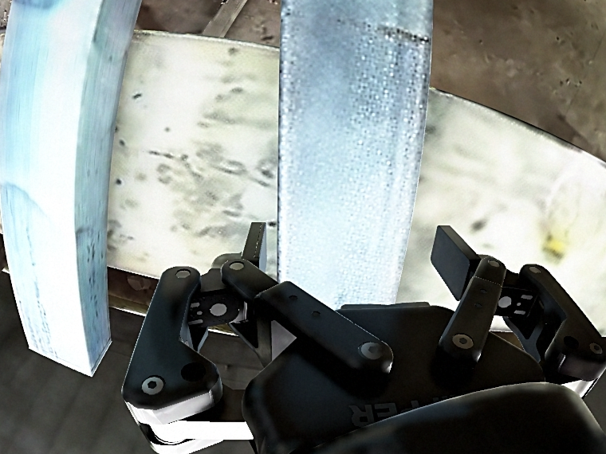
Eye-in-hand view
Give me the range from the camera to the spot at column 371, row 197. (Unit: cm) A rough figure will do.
17 cm
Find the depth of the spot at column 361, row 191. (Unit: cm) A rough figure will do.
17 cm
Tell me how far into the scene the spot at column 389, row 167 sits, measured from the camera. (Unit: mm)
164 mm
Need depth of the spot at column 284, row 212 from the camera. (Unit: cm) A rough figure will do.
17 cm
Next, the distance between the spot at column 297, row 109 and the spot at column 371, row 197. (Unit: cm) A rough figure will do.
6 cm
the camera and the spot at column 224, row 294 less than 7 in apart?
yes
